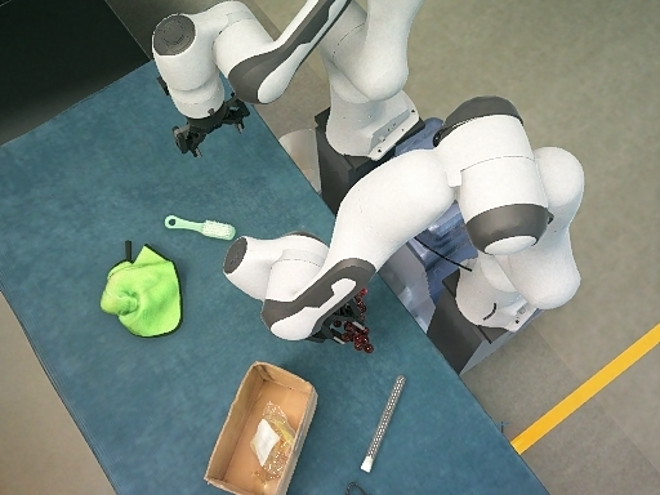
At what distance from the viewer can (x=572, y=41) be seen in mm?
2717

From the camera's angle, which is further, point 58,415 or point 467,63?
point 467,63

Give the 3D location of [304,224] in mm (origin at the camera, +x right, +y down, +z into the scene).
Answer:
(-57, -52, 1683)

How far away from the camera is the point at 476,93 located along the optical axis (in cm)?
265.3

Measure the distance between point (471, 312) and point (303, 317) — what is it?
0.53 meters

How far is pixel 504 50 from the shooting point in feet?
8.90

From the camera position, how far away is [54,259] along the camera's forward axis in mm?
1672

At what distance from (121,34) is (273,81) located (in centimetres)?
128.8

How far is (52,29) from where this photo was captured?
2.25 metres

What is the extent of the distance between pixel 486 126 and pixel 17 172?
123.8 cm

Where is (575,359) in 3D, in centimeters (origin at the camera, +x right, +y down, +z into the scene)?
(76.9, 34.9, 230.7)

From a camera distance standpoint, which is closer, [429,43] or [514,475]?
[514,475]

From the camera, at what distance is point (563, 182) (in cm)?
99.5

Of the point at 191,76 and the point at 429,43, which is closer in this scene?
the point at 191,76

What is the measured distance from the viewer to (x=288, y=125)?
263.1cm

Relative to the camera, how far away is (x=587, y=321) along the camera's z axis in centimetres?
234.8

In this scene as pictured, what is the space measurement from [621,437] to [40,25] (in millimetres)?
2166
